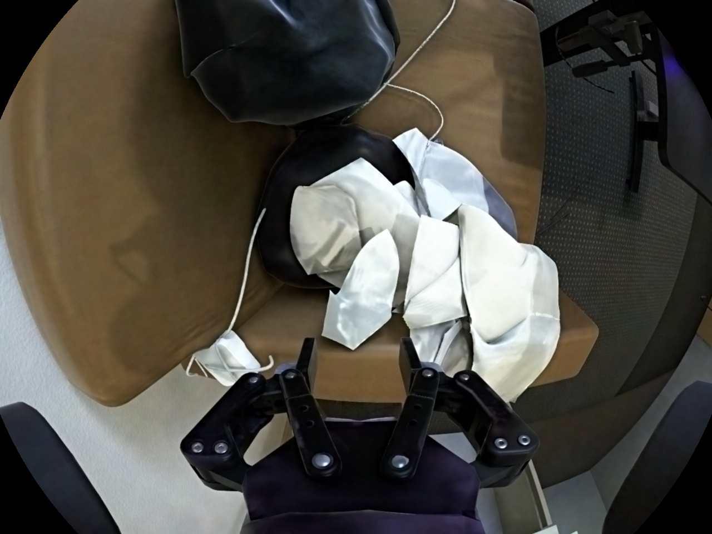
Looking at this photo, what's the depth of the white cable at (228, 330)? Use a full sentence. Answer: The white cable at (228, 330) is at a depth of 0.286 metres.
Relative to the camera, is the point at (347, 408) nearer than the point at (260, 10)? (yes/no) Answer: no
Depth of the point at (517, 377) from the viewer? Use a full sentence. Answer: The camera depth at the point at (517, 377) is 0.281 metres.
Does the gap between the lens and the point at (134, 254) exceed 0.08 metres? (yes/no) Answer: yes
I'm checking: the point at (166, 204) further than 0.5 metres from the camera? (yes/no) Answer: no
At what distance from the camera does the point at (159, 375) appear? Use a full sentence. Answer: From the lens, the point at (159, 375) is about 0.218 metres away.
Range to the point at (187, 189)? Use a full sentence. Answer: Along the camera's viewing axis, the point at (187, 189) is 0.224 metres out.
